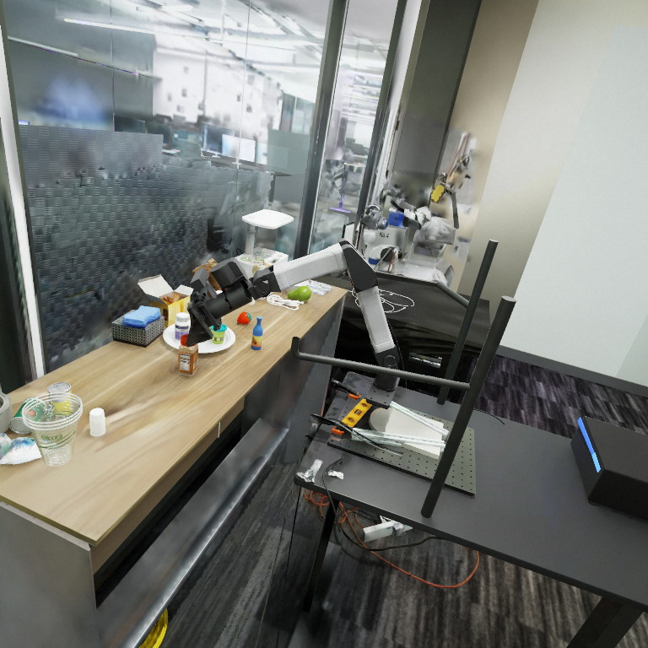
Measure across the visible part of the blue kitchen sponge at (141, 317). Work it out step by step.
Physical size ≈ 9.0 cm
Edges: (125, 315), (157, 319)
Apparent size = sqrt((157 - 125)^2 + (319 - 315)^2) = 32 px
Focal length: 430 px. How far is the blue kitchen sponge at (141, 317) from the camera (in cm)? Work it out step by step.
Distance = focal length * physical size / apparent size = 430 * 9.0 / 32 = 120.9 cm
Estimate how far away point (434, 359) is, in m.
2.06
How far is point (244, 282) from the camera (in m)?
1.10
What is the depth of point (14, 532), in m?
0.77
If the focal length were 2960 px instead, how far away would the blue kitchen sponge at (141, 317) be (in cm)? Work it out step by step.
Distance = focal length * physical size / apparent size = 2960 * 9.0 / 32 = 832.5 cm
